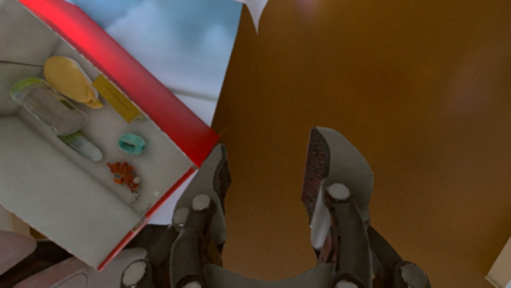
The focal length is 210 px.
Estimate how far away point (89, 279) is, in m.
0.464
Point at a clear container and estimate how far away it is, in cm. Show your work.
Pixel: (60, 122)
Opposite edges: (42, 120), (61, 96)
Span in the image = sqrt((61 - 42)**2 + (120 - 96)**2) = 31 px
Actual span ~ 4.1 cm
Depth = focal length * actual span / span in the image = 210 * 4.1 / 31 = 27.8 cm
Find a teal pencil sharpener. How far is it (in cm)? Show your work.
Pixel: (128, 146)
Opposite edges: (131, 133), (131, 154)
Span in the image = 154 - 133 = 21 px
Actual span ~ 3.0 cm
Depth = focal length * actual span / span in the image = 210 * 3.0 / 21 = 30.0 cm
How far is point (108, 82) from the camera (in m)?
0.272
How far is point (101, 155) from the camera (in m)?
0.323
